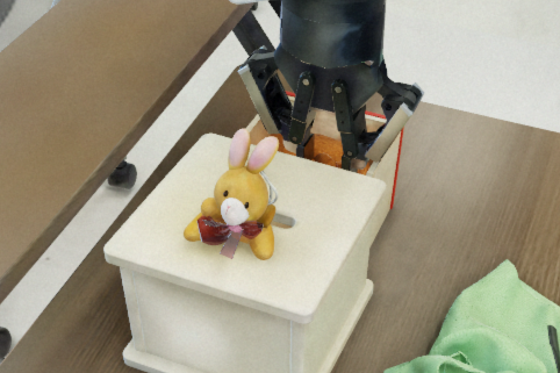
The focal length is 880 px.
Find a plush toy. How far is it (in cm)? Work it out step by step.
Location: (237, 199)
Endpoints: (223, 255), (272, 136)
Size in pixels = sqrt((272 - 223)^2 + (255 - 136)^2) = 129 px
Real size: about 8.0 cm
Distance = focal length * real size / size in pixels = 880 * 8.0 / 129 = 54.6 cm
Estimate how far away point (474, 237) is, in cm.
77.1
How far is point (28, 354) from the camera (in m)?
0.656
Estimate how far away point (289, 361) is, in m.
0.595
